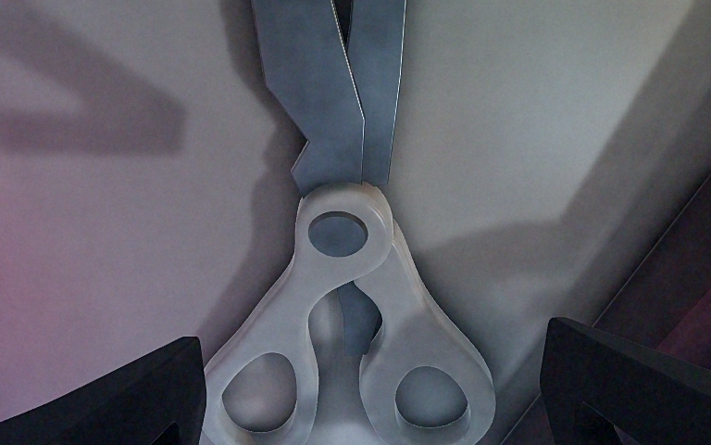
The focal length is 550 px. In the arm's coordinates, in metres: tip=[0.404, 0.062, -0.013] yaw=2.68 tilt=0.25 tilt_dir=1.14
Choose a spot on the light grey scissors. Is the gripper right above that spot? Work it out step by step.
Light grey scissors: at (415, 327)
Going straight down, the gripper lands at: (366, 196)
Offset right in the picture ≈ 0.016 m
Offset up in the picture ≈ -0.048 m
Picture right, in the arm's axes = (cos(yaw), sin(yaw)) = (cos(2.68), sin(2.68)) = (-0.895, 0.445)
Picture up, in the arm's axes = (-sin(yaw), cos(yaw)) = (-0.445, -0.895)
Move = offset right × picture right + offset up × picture up = 0.016 × (-0.895, 0.445) + (-0.048) × (-0.445, -0.895) = (0.007, 0.050) m
New position = tip + move = (0.404, 0.062) + (0.007, 0.050) = (0.411, 0.112) m
Length of the move = √(0.007² + 0.050²) = 0.050 m
Lined up (within 0.02 m)? 0.050 ≥ 0.02, so no
